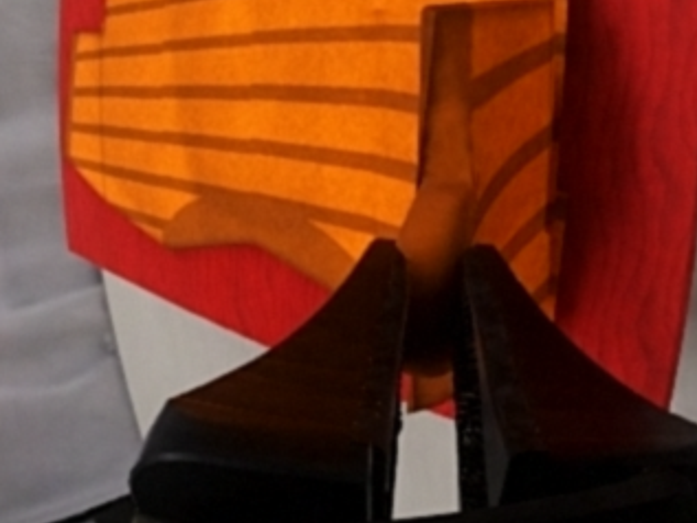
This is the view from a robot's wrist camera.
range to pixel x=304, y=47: 25.5 cm.
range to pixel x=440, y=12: 11.3 cm.
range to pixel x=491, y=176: 13.6 cm.
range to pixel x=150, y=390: 66.0 cm.
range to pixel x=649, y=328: 18.8 cm.
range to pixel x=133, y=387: 69.2 cm.
